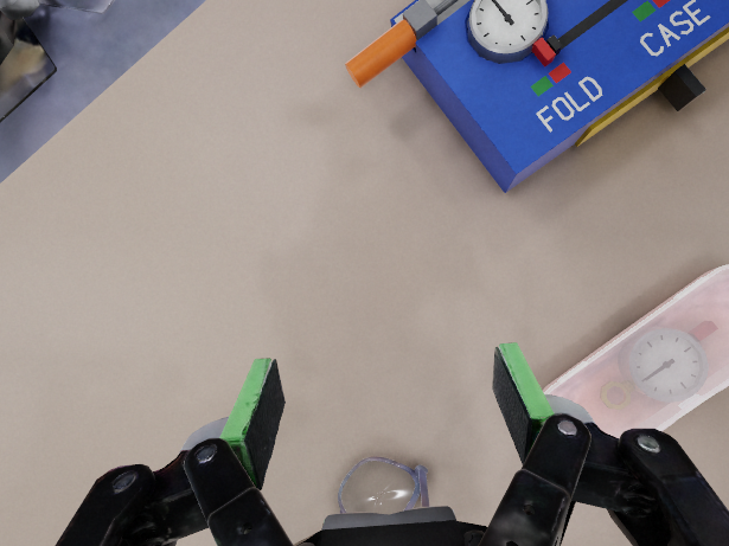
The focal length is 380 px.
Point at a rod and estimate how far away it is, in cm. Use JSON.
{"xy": [389, 50], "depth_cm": 24.1}
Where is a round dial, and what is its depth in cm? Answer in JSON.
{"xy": [493, 38], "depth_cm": 23.3}
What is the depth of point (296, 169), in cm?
29.7
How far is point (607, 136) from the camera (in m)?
0.27
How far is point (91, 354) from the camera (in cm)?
31.2
